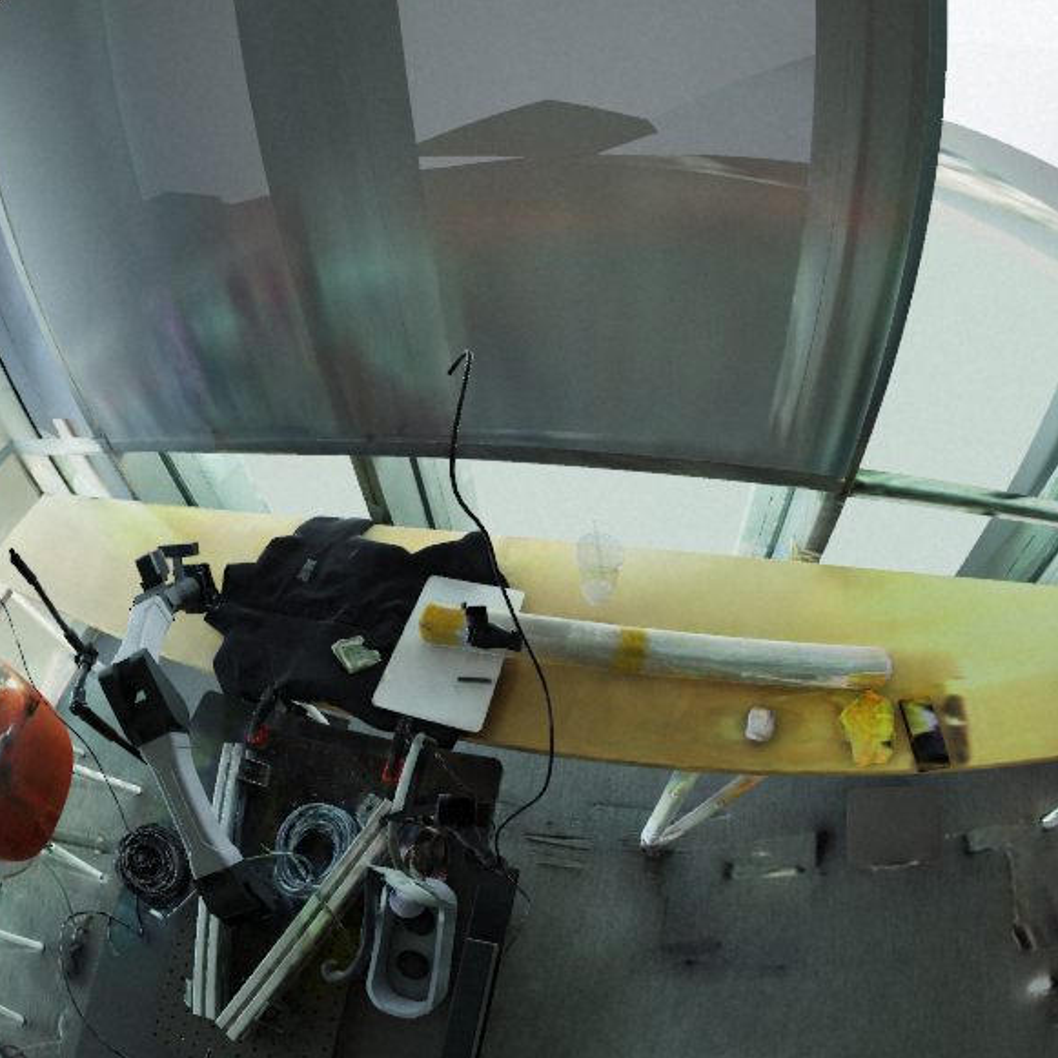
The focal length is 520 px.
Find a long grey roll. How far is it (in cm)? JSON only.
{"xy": [787, 665], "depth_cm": 77.5}
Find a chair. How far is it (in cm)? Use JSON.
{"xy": [22, 807], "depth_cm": 85.5}
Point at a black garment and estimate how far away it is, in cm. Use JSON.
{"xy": [288, 609], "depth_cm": 99.8}
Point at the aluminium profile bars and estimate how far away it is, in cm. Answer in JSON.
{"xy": [246, 1000], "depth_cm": 42.3}
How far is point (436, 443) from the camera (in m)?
1.028
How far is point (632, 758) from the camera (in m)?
0.757
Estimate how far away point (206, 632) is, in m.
0.978
